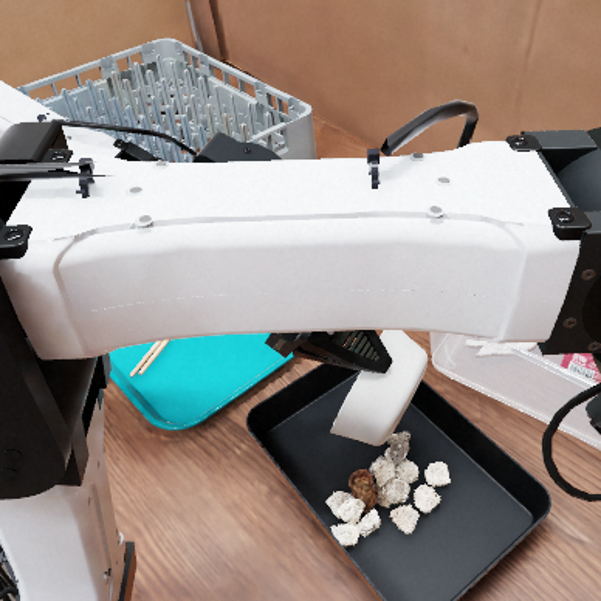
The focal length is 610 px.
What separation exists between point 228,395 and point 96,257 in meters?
0.557

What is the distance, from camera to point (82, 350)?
21.4 cm

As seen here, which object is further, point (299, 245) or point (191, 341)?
point (191, 341)

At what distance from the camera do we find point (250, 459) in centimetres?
67.9

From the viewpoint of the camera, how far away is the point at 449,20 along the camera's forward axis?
845mm

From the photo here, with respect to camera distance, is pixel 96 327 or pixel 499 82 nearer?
pixel 96 327

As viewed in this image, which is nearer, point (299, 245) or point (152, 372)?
point (299, 245)

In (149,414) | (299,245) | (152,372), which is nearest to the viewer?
(299,245)

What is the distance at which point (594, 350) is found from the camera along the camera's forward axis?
220 mm

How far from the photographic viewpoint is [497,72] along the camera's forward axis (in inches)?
32.52

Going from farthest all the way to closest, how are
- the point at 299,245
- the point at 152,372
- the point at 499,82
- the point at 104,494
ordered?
the point at 499,82 → the point at 152,372 → the point at 104,494 → the point at 299,245

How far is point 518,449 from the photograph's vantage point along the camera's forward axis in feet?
2.176

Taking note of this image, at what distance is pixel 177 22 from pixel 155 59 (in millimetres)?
141

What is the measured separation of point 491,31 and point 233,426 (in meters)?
0.612

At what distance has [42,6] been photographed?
3.888ft

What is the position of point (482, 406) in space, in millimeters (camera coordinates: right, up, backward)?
(208, -120, -705)

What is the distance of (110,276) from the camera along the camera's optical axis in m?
0.196

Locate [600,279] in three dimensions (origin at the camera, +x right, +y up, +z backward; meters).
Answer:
(0.096, 0.007, -0.195)

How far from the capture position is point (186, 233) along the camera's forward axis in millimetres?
193

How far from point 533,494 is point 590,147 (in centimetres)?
46.5

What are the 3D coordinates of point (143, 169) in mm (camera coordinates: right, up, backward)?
(-56, 46, -215)

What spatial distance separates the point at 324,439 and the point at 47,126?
0.517 metres

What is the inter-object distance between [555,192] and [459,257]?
1.55 inches
